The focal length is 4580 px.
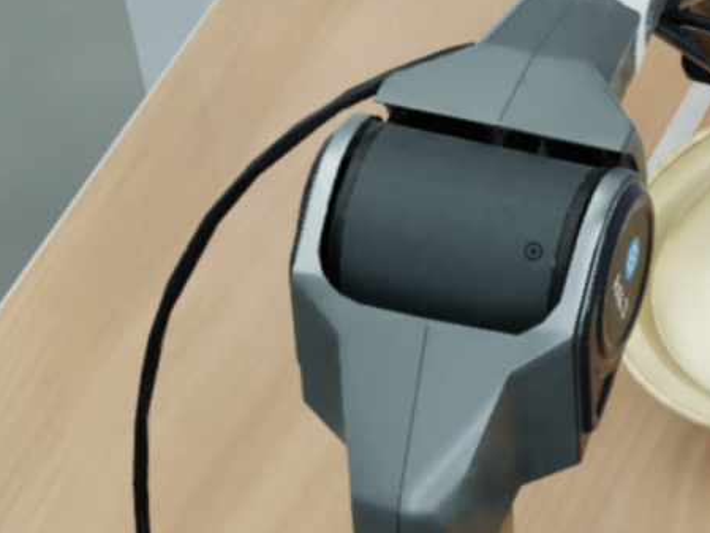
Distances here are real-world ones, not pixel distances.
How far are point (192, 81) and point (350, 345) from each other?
2.102 ft

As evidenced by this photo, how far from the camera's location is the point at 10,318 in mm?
1902

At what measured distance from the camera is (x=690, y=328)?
70.20 inches

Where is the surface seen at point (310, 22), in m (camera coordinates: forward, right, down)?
(1.998, -0.019, -0.106)

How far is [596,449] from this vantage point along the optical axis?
6.003 feet

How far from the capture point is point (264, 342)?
188.1cm

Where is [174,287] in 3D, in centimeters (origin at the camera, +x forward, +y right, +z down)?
(152.5, -6.0, 0.7)

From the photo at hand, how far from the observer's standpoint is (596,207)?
1339 mm

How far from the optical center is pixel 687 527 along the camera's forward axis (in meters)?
1.800

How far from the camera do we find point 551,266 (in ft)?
4.388

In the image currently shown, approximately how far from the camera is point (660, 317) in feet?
5.887

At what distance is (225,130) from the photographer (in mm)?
1961

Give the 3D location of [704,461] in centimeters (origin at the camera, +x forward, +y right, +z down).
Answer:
(182.1, 13.9, 7.7)

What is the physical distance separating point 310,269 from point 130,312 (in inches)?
21.66
